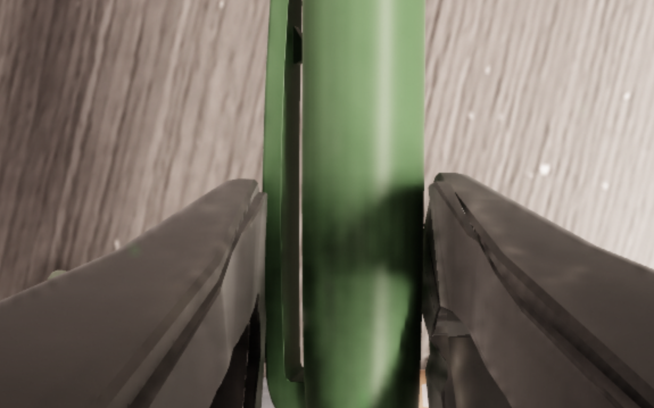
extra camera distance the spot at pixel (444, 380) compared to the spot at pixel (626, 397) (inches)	1.6
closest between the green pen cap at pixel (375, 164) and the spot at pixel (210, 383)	spot at pixel (210, 383)
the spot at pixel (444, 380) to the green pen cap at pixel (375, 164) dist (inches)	0.9
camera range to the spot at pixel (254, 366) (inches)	3.1
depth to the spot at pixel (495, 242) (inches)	2.2
